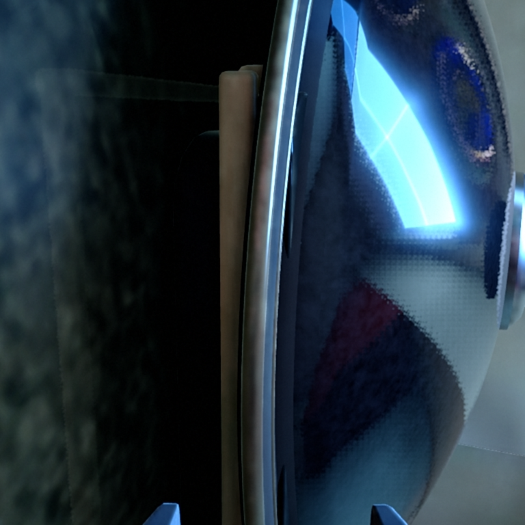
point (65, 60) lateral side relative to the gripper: left
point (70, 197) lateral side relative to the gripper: left
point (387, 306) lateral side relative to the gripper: right
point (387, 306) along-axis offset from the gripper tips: 2.4 in
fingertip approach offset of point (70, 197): 1.3 in
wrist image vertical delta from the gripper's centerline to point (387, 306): up: 0.6 in
